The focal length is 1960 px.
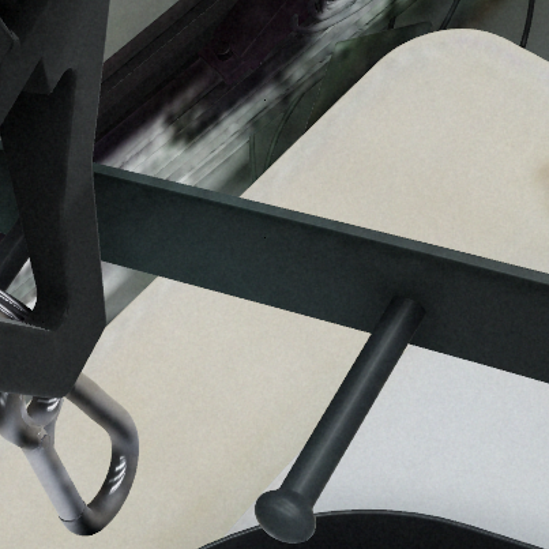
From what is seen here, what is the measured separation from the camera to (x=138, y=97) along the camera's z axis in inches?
55.26

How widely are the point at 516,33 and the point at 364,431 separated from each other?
37.53 inches

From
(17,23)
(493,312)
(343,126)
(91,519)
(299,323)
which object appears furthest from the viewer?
(343,126)

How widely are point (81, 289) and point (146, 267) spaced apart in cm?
2.9

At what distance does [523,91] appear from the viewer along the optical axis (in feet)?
1.84

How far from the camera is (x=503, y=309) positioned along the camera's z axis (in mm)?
265

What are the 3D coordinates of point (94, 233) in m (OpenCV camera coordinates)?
(-0.026, -0.006, 0.282)

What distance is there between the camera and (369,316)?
288mm

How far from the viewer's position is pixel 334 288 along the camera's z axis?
28.6cm

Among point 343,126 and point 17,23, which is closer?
point 17,23

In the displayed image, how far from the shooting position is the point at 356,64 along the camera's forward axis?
1.38 meters

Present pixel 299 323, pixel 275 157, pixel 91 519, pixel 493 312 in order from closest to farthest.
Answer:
pixel 493 312
pixel 91 519
pixel 299 323
pixel 275 157

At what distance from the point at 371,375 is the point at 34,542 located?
0.27 metres

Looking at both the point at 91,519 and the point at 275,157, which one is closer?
the point at 91,519

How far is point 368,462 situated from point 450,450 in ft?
0.07

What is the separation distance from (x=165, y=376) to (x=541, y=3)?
92.9cm

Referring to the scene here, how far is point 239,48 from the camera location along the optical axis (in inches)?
55.11

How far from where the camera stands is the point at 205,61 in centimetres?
141.6

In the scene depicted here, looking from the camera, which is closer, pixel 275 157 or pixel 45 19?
pixel 45 19

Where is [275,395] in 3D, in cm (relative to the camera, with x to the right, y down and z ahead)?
(0.0, 3.2, 52.6)

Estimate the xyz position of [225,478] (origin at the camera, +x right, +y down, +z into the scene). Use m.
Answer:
(-0.013, 0.054, 0.515)

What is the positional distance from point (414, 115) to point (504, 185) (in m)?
0.04

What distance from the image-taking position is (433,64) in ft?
1.89
